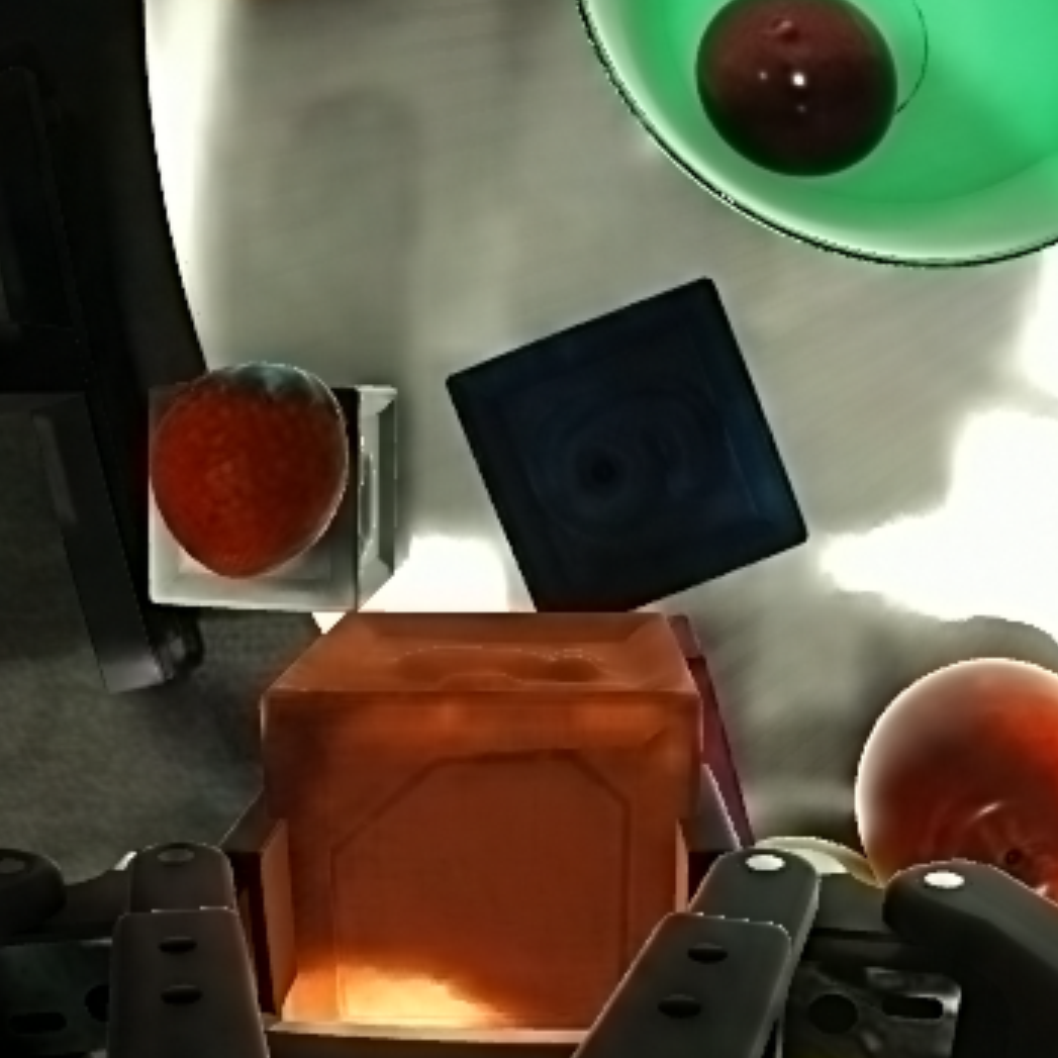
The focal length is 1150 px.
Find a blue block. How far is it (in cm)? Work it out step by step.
Location: (610, 450)
Edge pixels: (494, 510), (762, 406)
Size in the image = √((762 − 494)² + (510 − 406)²) = 287 px
True size ≈ 5.4 cm
Depth = focal length × true size / size in the image = 1150 × 5.4 / 287 = 21.6 cm
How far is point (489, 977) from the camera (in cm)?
14.0
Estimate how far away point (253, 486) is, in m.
0.230
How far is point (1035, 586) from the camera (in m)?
0.326
